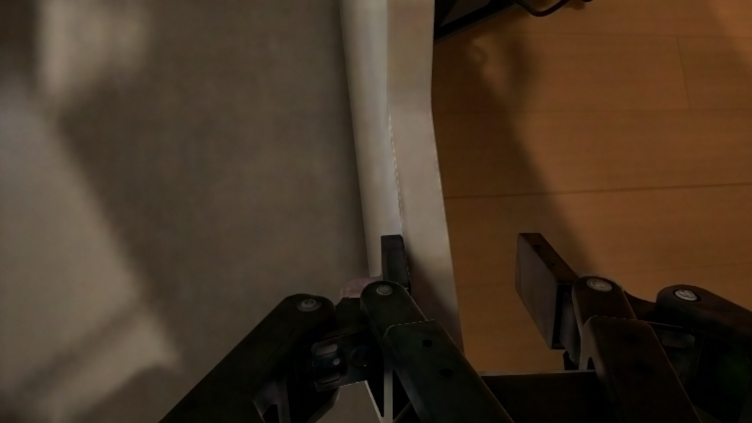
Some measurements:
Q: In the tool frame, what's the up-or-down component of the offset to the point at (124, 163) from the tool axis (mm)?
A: up by 21
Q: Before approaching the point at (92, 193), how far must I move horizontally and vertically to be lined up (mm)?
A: left by 151, up by 10
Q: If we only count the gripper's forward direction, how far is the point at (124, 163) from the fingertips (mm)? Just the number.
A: 59
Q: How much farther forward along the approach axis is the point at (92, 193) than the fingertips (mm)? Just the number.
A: 51
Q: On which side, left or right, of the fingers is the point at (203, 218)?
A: left
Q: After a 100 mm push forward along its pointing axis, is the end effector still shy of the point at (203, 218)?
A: no
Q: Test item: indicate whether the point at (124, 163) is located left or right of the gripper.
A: left
